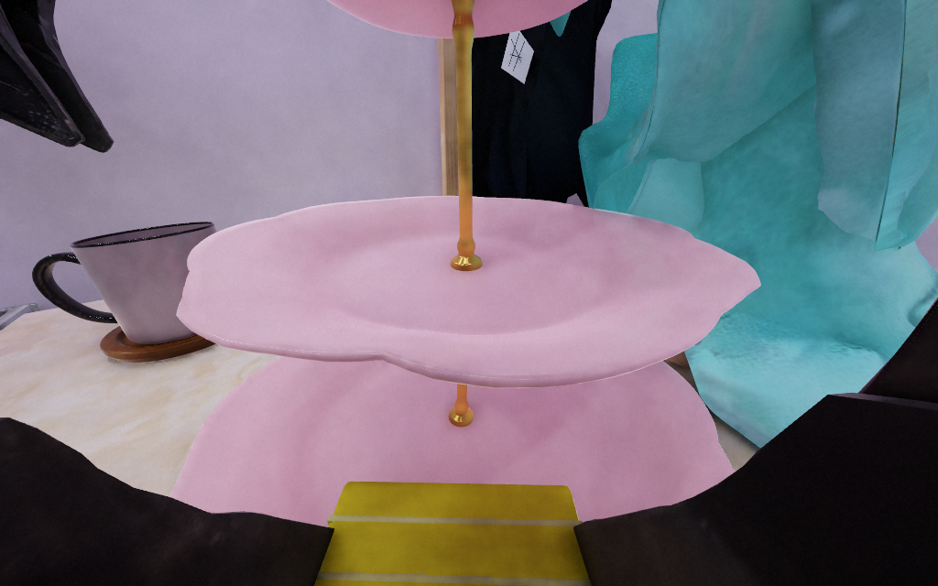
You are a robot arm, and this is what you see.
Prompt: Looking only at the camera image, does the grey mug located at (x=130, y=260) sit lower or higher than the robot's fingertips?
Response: higher

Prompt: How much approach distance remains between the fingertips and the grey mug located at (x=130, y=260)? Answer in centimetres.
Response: 14.8 cm

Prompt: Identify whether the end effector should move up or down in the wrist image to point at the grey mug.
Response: up

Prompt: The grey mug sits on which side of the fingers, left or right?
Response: left

